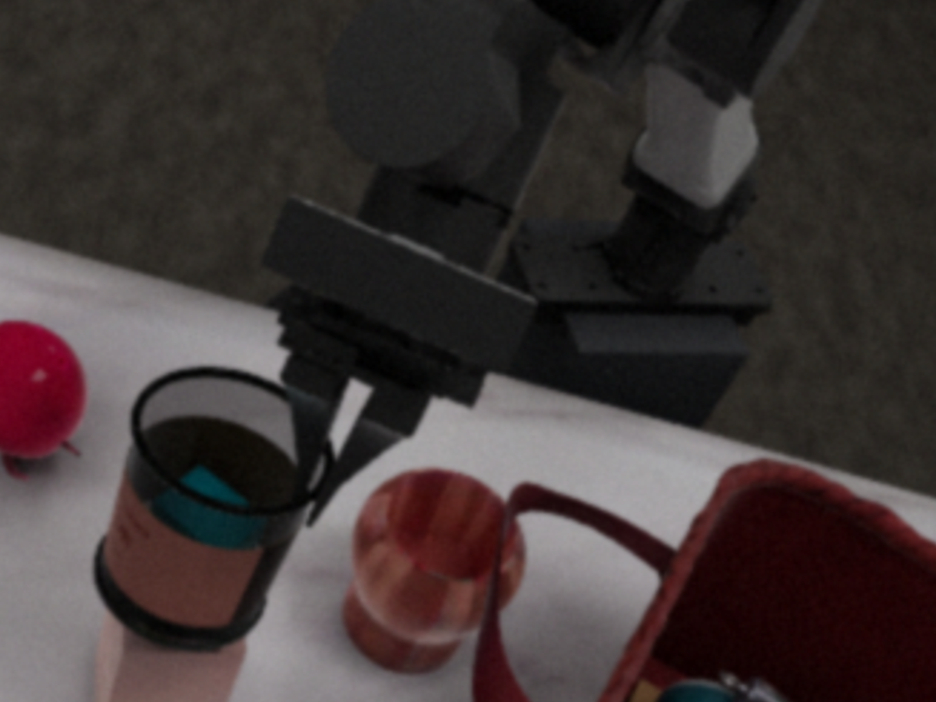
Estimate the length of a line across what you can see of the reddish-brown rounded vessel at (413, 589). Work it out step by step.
Physical size ≈ 12.1 cm
Endpoints: (396, 672), (439, 467)
Apparent size = √((439 - 396)² + (672 - 467)²) = 209 px
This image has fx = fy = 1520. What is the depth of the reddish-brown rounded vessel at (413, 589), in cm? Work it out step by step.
Distance = focal length × physical size / apparent size = 1520 × 12.1 / 209 = 88.0 cm
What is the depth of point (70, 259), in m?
1.043
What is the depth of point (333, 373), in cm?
56.5
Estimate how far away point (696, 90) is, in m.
0.822
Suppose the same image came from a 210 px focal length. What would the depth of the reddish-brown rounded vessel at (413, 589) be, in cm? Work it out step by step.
Distance = focal length × physical size / apparent size = 210 × 12.1 / 209 = 12.2 cm
